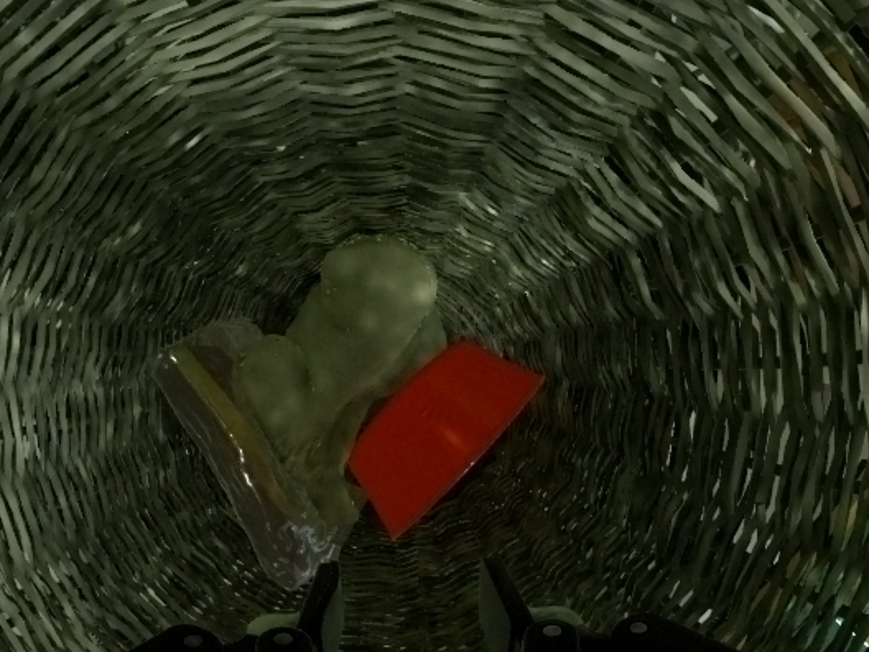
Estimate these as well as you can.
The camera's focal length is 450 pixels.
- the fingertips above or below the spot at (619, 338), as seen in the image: below
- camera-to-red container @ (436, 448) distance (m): 0.177
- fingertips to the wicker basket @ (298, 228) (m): left by 0.054, up by 0.134, forward by 0.096
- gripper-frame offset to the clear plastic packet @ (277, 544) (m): left by 0.061, down by 0.026, forward by 0.078
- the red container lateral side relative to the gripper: right
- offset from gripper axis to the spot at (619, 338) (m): right by 0.085, up by 0.075
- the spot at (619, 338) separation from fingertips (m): 0.119
